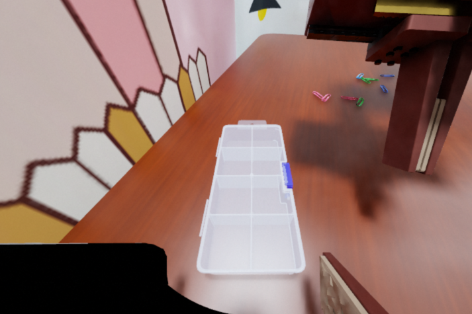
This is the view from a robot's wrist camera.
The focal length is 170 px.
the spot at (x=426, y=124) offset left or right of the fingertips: right by 3.9 in
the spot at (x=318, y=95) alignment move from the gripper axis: right by 4.5 in, up by 6.4 in
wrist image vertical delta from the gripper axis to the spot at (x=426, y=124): up by 2.9 in
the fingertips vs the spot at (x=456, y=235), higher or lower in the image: lower
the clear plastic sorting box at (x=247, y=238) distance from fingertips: 1.3 in
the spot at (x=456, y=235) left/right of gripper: right
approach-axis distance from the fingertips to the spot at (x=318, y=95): 7.3 in
